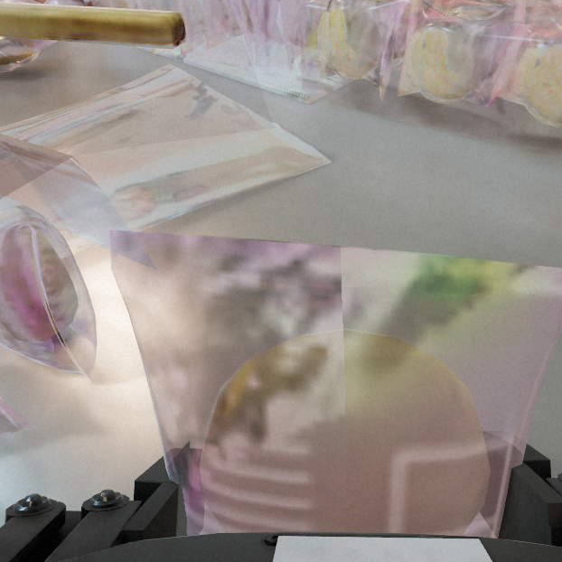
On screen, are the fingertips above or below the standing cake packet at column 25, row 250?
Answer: Below.
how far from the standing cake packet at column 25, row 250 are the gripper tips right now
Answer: 12.6 cm.
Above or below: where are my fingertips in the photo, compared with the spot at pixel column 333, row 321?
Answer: Below.
